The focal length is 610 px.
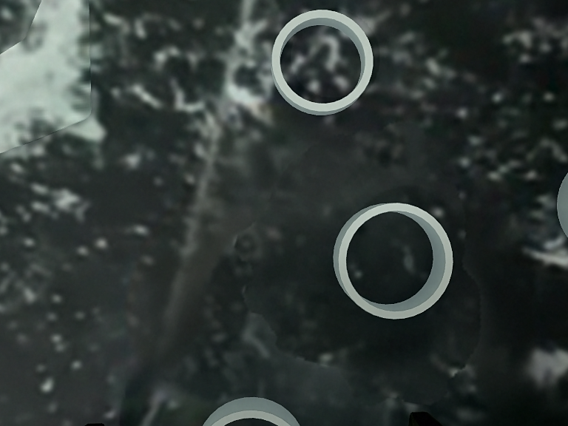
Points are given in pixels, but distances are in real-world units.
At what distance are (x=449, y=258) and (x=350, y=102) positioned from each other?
3.3cm

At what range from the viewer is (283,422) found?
105mm

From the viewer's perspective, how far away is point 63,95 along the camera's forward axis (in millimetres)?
109

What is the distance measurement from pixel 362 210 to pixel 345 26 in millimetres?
33

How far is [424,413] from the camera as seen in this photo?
102 mm

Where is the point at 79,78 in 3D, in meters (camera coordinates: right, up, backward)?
(-0.036, 0.024, -0.109)

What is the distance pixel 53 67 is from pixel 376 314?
72mm

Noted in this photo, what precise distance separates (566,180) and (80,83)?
91mm

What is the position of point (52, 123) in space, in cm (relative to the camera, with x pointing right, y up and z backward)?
(-4.1, 1.6, -10.9)

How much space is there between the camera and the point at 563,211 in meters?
0.112

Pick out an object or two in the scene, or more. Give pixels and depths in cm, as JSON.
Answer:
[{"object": "light grey ring", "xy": [336, 106], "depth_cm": 10.9}]

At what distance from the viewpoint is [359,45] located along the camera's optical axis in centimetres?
11.1

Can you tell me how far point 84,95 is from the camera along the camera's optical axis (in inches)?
4.31

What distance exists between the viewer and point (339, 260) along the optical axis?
10.5 cm
